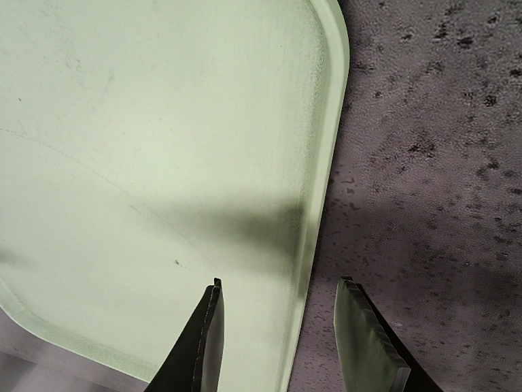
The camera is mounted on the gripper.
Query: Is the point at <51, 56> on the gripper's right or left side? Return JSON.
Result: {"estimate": "left"}
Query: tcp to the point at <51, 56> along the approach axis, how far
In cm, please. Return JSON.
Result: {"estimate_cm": 5.9}
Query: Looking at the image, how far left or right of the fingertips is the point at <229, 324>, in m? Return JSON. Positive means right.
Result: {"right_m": -0.026}
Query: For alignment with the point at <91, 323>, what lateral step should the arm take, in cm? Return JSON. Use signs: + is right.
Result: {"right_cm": -15.1}
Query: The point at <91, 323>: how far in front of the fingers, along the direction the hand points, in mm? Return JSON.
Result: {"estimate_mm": 141}
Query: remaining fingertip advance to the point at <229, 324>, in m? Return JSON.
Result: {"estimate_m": 0.076}
